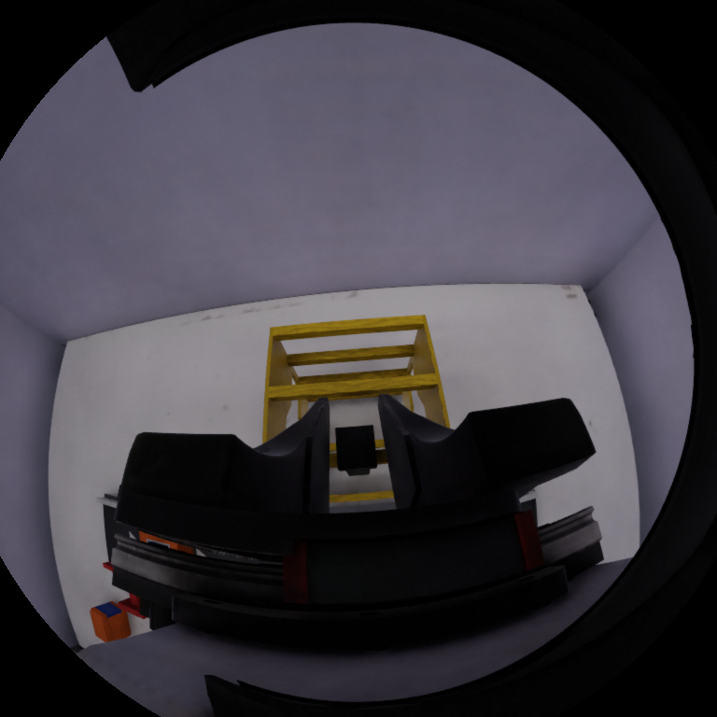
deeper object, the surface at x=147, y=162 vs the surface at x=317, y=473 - The surface at x=147, y=162.
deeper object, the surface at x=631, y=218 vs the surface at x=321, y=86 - The surface at x=631, y=218.
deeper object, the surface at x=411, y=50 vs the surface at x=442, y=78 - The surface at x=442, y=78.
